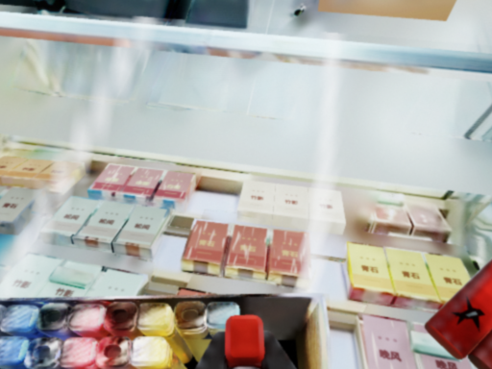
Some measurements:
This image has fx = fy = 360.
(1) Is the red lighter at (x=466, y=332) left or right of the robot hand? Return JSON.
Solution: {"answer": "right"}
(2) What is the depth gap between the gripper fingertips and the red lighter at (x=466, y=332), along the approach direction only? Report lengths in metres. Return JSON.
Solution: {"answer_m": 0.068}
